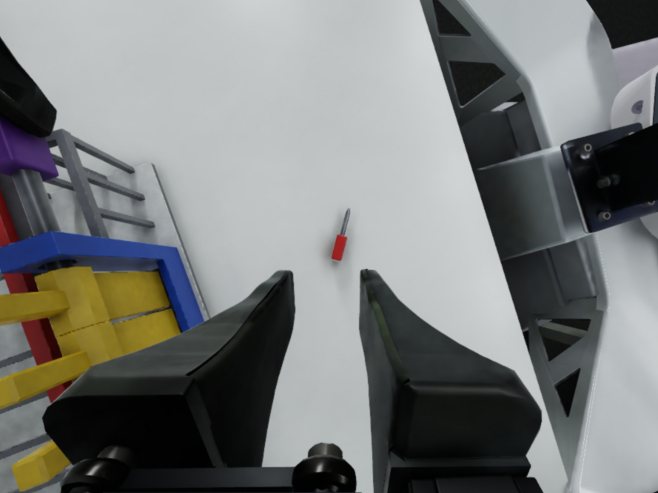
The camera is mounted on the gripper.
(1) I'd like the distance from the camera to the surface at (238,140). Reply in plain English.
Solution: Its depth is about 219 mm.
(2) Depth to the surface at (104,171), please. Reply in plain English.
Solution: About 215 mm.
(3) Under 100 mm from the camera, the surface at (386,291)?
Solution: yes
